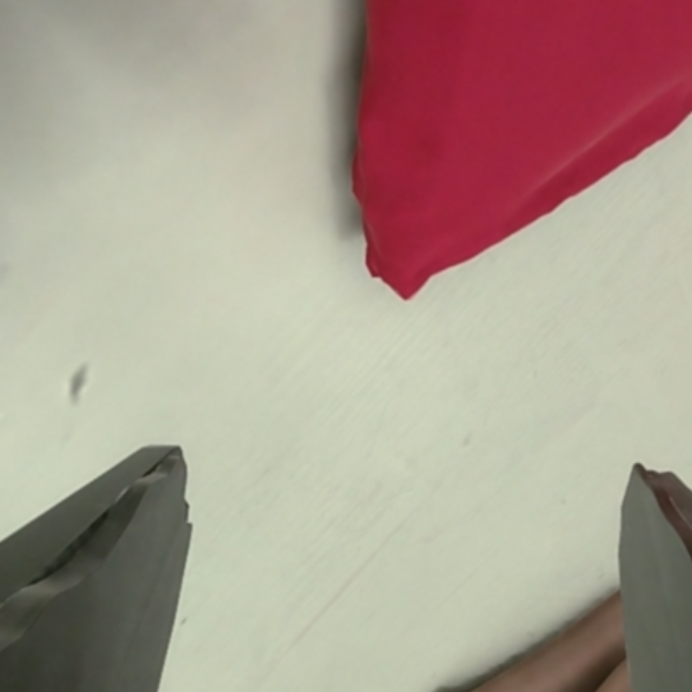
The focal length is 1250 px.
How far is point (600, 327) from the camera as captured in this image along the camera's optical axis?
323mm

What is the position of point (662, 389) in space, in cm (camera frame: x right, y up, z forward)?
(9.8, -1.4, 38.8)

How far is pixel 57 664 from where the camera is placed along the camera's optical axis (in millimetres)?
98

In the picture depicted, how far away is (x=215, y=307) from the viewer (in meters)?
0.21

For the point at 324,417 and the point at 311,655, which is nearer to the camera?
the point at 324,417

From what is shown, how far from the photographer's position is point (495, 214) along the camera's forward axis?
0.21m

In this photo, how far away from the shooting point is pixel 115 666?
0.12 metres

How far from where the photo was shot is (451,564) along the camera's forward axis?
358 mm

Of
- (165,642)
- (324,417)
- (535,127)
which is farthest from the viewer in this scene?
(324,417)

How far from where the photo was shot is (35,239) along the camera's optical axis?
17.1 centimetres

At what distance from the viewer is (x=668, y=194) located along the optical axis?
30.0cm

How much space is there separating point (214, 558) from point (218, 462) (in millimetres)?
32

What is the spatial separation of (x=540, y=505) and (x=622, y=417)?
37 millimetres

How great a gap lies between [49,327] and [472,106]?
69 millimetres

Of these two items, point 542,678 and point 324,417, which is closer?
point 324,417

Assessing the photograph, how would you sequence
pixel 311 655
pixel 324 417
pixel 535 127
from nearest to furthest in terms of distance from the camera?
pixel 535 127, pixel 324 417, pixel 311 655

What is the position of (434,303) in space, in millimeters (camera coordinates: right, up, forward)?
(18, 9, 256)

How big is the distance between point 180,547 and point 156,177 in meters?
0.06

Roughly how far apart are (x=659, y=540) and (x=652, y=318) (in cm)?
22.6

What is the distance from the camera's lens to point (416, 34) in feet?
0.56

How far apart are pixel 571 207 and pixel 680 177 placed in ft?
0.14

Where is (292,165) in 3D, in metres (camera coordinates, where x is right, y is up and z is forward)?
(-0.008, 0.028, 0.197)
